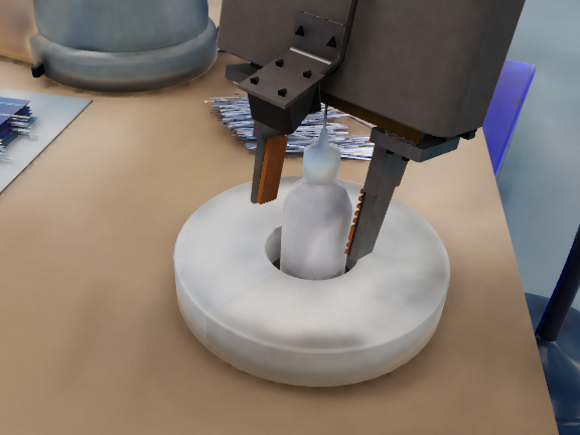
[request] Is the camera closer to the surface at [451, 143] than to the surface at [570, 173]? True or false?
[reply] True.
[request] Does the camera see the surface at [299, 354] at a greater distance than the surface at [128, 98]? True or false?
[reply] False.
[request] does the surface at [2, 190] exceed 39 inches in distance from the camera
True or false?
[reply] False.
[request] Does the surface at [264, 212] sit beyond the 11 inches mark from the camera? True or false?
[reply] True.
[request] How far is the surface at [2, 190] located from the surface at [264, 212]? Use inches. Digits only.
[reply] 7.3
